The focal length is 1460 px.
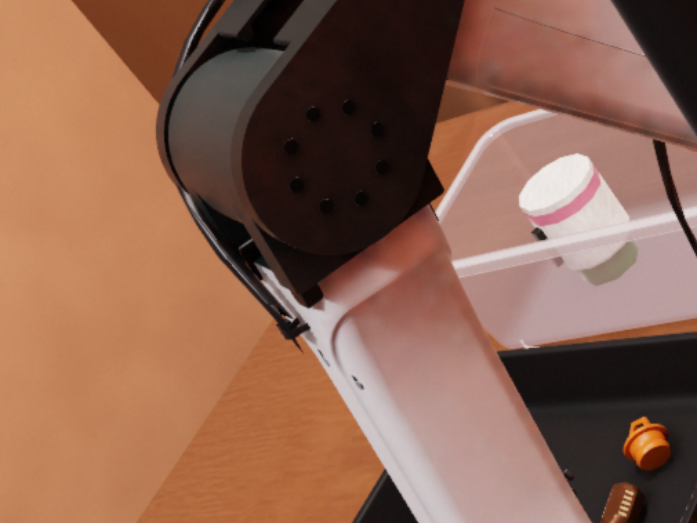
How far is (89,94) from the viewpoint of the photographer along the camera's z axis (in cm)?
165.8

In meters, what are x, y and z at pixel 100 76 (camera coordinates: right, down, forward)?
(-0.276, -0.207, 1.672)

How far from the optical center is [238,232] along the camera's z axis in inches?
20.71

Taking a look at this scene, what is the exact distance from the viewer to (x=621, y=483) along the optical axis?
34.01 inches

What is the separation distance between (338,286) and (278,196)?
0.046 m

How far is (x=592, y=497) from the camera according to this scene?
90.4 centimetres

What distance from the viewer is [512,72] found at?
504mm

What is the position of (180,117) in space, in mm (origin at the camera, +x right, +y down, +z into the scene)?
(-57, -49, 511)

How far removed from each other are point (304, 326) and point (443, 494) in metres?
0.081

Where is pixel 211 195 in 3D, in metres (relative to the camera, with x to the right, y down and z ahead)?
(-0.045, -0.022, 0.498)

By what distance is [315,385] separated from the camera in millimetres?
1249

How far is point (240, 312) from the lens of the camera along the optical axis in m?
1.757

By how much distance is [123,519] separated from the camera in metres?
1.601

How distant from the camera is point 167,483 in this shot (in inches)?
50.40
